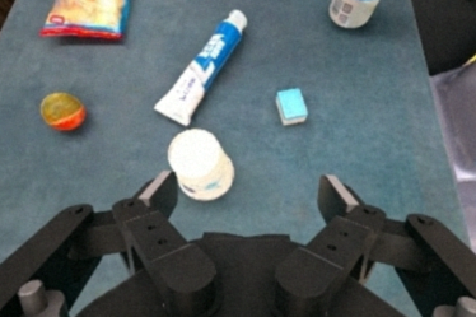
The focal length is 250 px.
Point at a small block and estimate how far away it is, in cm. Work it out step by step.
Position in the image: (295, 106)
Edges: (286, 90), (296, 123)
Size in the image = sqrt((296 - 286)**2 + (123 - 90)**2) = 34 px
Actual size ~ 4.7 cm
Depth = focal length * actual size / size in the image = 250 * 4.7 / 34 = 34.6 cm
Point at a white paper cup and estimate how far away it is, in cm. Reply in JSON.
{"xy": [203, 163], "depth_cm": 25.2}
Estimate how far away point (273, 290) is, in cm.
6.3
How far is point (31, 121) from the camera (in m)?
0.358
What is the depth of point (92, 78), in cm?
38.2
